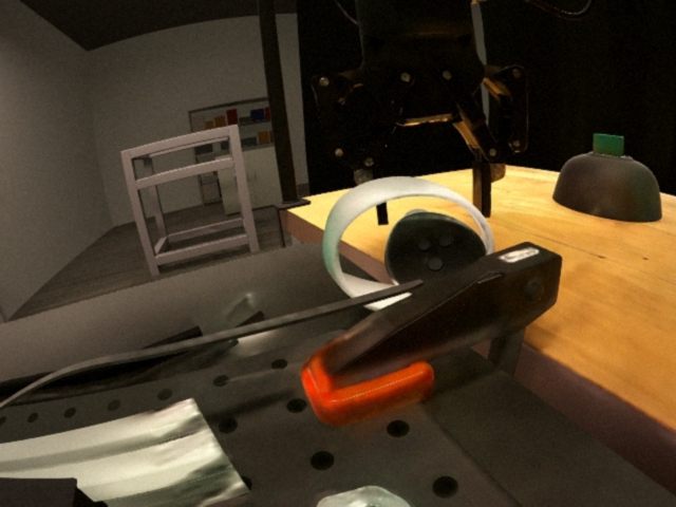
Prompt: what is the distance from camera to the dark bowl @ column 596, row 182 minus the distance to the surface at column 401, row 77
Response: 0.109m.

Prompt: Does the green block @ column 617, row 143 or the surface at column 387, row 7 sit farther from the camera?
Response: The green block @ column 617, row 143.

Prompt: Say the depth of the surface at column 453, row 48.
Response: 0.160m.

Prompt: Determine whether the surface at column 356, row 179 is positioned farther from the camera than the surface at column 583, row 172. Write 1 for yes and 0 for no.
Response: 0

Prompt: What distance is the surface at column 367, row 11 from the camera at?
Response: 0.150m.

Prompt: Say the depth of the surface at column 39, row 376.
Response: 0.111m.

